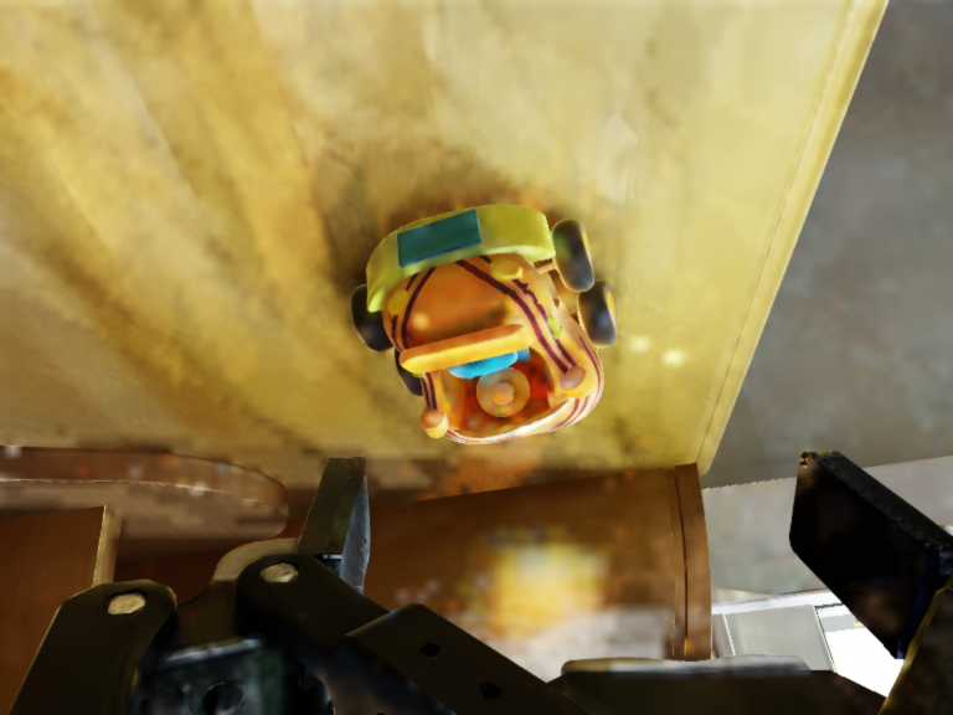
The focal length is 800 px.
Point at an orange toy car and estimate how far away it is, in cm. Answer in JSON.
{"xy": [442, 304], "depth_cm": 28.1}
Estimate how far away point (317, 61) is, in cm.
24.6
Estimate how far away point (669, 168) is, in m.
0.302
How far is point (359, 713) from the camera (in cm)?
8.8
